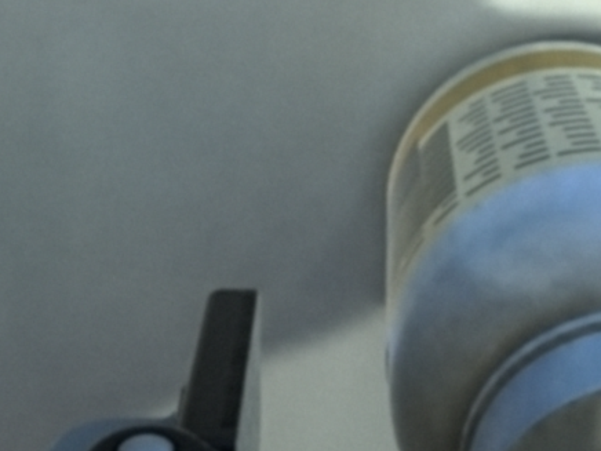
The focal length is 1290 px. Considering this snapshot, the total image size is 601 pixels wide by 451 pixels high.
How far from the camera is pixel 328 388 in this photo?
24.2cm

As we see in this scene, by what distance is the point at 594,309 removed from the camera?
0.141 m

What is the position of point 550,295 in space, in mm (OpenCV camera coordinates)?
(27, 8, 141)

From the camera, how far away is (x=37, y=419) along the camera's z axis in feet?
0.818

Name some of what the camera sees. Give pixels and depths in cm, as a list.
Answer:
- white bottle [538, 196]: 15.1 cm

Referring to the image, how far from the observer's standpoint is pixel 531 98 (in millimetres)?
183

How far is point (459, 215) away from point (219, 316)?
0.033 metres

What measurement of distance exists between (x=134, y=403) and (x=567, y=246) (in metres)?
0.125

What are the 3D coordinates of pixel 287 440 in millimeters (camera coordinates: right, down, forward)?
(-3, 41, 247)

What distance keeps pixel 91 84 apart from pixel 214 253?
0.122 feet

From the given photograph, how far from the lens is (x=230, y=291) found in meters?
0.154

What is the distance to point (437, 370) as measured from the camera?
148 millimetres

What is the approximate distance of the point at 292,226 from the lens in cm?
23.0

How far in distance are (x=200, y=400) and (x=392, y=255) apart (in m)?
0.060

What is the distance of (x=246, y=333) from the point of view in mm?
144
